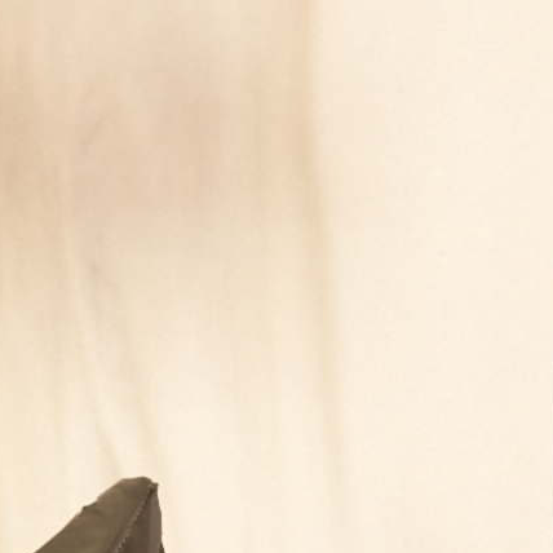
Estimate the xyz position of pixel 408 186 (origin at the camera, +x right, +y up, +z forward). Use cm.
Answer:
(3.0, 2.0, 22.3)

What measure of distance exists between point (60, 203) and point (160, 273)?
28 millimetres

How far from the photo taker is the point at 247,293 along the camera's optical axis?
0.240m

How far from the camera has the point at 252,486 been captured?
0.248 m

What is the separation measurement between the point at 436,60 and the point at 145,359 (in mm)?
97

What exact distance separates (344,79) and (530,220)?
0.056 meters

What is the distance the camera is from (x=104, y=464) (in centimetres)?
25.3

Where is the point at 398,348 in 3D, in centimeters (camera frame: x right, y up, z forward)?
(2.9, -1.7, 23.2)

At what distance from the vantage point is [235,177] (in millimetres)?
235

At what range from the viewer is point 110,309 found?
24.0cm

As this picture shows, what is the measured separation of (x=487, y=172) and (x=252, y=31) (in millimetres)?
62

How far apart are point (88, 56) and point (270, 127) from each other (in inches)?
1.68

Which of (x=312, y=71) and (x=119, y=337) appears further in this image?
(x=119, y=337)

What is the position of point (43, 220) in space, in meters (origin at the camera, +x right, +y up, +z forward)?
(-0.054, 0.013, 0.237)

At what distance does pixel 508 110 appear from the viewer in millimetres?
225

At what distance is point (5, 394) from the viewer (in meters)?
0.256

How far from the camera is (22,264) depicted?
24.4 centimetres

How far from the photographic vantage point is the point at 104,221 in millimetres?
234

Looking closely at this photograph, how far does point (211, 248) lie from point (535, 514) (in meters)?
0.109
